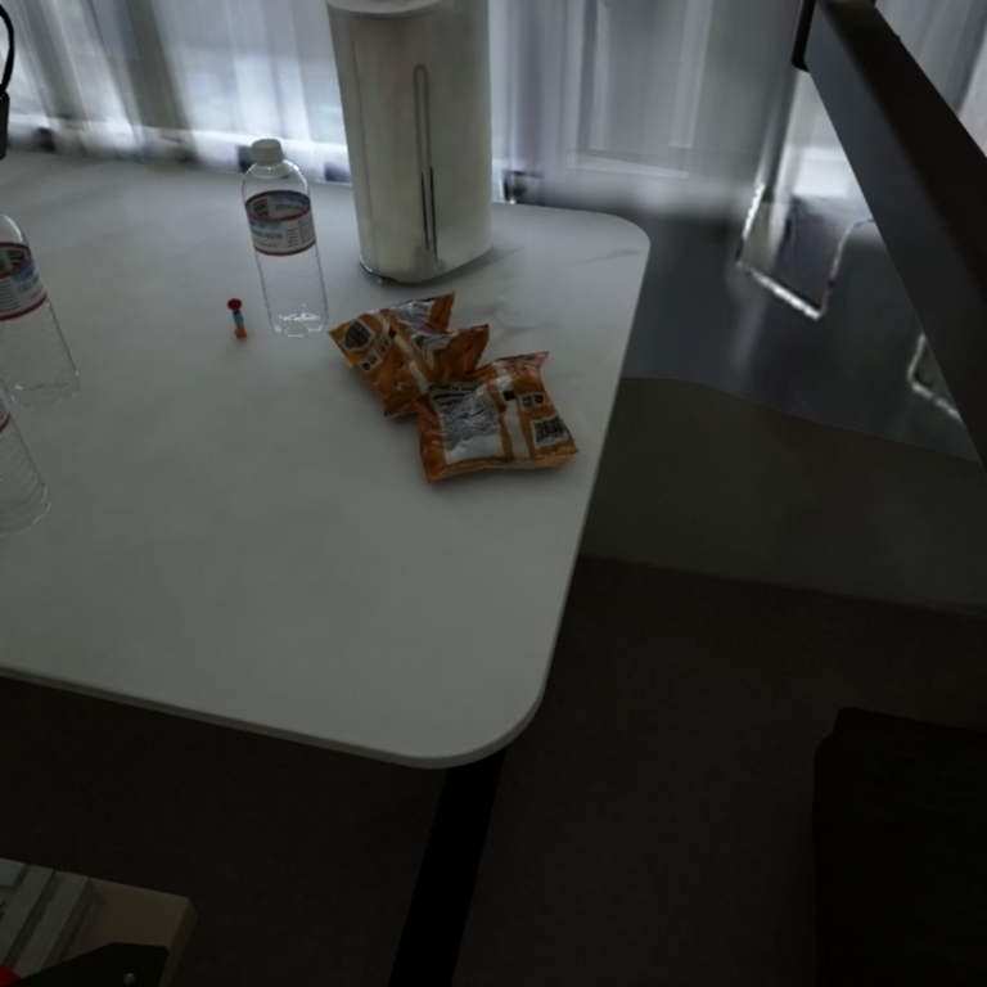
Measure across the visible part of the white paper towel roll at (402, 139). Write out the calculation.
Actual size ≈ 15.4 cm
Endpoints: (345, 141), (491, 137)
Size in the image = sqrt((491 - 345)^2 + (141 - 137)^2) = 146 px
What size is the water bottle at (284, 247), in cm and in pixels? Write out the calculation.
Actual size ≈ 17.5 cm
Endpoints: (271, 165), (299, 337)
Size in the image = sqrt((299 - 271)^2 + (337 - 165)^2) = 174 px
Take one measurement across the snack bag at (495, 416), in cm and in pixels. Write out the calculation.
Actual size ≈ 12.4 cm
Endpoints: (417, 427), (554, 408)
Size in the image = sqrt((554 - 417)^2 + (427 - 408)^2) = 138 px
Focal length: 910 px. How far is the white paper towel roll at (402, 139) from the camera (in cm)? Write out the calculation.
Depth = focal length * actual size / size in the image = 910 * 15.4 / 146 = 96.0 cm
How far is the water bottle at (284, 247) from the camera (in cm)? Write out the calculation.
Depth = focal length * actual size / size in the image = 910 * 17.5 / 174 = 91.5 cm
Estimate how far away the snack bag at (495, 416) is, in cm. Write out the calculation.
Depth = focal length * actual size / size in the image = 910 * 12.4 / 138 = 81.8 cm
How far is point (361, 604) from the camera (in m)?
0.694
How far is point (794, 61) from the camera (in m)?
0.342
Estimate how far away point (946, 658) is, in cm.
156.1
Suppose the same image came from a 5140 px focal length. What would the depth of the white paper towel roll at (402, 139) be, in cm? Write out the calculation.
Depth = focal length * actual size / size in the image = 5140 * 15.4 / 146 = 542.2 cm
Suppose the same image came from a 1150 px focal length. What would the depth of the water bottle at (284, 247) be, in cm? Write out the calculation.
Depth = focal length * actual size / size in the image = 1150 * 17.5 / 174 = 115.7 cm
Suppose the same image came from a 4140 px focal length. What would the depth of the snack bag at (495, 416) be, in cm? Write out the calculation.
Depth = focal length * actual size / size in the image = 4140 * 12.4 / 138 = 372.0 cm
